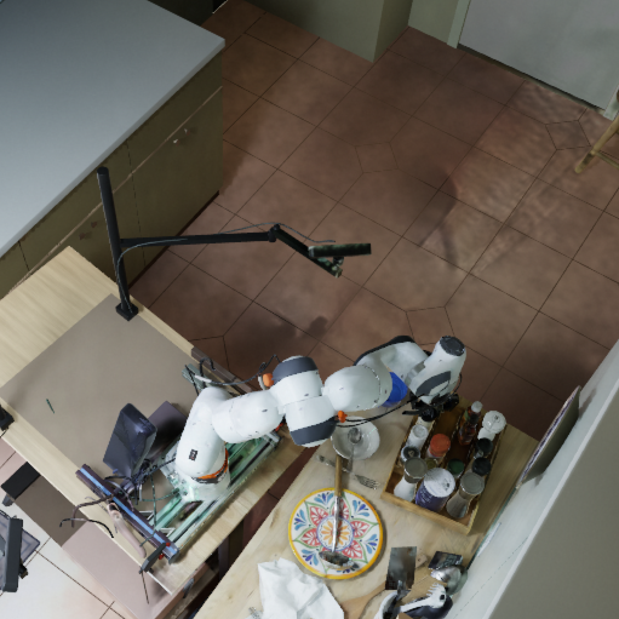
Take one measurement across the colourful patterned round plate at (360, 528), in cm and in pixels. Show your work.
Actual size ≈ 26.7 cm
Edge pixels: (288, 532), (382, 532)
Size in pixels = 382 - 288 = 94 px
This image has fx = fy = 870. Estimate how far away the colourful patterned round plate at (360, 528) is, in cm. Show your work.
Depth = focal length × actual size / size in pixels = 870 × 26.7 / 94 = 247.1 cm
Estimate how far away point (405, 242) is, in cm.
417.3
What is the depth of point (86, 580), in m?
3.34
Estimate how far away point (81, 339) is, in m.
2.85
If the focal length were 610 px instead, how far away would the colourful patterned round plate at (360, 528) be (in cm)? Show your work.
Depth = focal length × actual size / size in pixels = 610 × 26.7 / 94 = 173.3 cm
